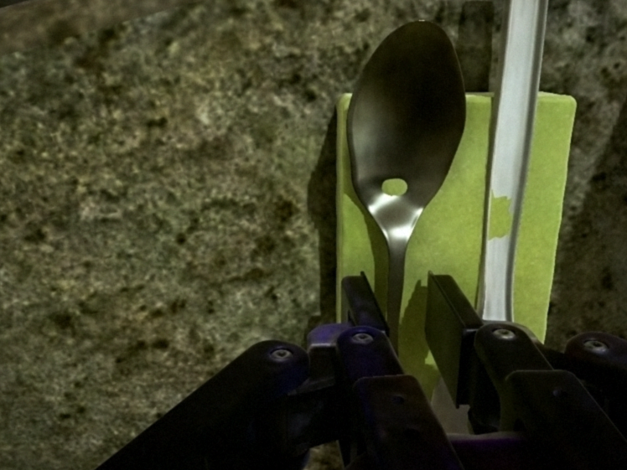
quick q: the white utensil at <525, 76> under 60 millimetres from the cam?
no
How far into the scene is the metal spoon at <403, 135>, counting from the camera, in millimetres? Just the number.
158
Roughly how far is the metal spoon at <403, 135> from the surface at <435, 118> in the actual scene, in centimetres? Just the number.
1.0
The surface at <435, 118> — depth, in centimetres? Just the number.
15.4
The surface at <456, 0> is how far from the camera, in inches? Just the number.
6.7
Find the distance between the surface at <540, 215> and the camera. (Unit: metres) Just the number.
0.172
